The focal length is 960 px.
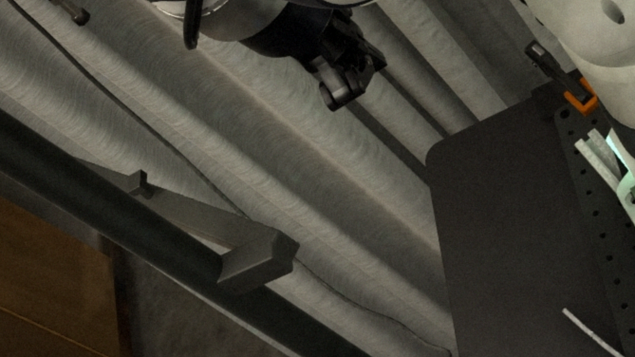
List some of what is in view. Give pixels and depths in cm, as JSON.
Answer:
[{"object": "pantry door", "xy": [42, 257], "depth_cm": 234.5}]

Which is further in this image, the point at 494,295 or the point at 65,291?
the point at 65,291

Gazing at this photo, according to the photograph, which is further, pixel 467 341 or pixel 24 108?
pixel 24 108

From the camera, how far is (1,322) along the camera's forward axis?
209.9cm

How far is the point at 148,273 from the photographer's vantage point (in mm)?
2649

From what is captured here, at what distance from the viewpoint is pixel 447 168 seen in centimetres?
107.0

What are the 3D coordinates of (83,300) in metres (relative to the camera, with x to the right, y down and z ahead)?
(-0.580, 0.302, 2.386)

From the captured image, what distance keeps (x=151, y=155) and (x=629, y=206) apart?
0.66m

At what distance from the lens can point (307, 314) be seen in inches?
25.56

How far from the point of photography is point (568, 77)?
97.7 centimetres

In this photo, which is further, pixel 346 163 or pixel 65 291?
pixel 65 291

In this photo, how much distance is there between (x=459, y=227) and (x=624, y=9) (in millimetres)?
528

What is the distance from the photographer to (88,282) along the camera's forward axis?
2.45 metres

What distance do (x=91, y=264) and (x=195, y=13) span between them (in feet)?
6.74

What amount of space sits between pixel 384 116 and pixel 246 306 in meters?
0.72

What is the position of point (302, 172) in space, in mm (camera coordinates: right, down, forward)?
(-22, -9, 1419)

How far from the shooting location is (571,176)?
947 mm

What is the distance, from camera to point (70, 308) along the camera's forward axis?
2328mm
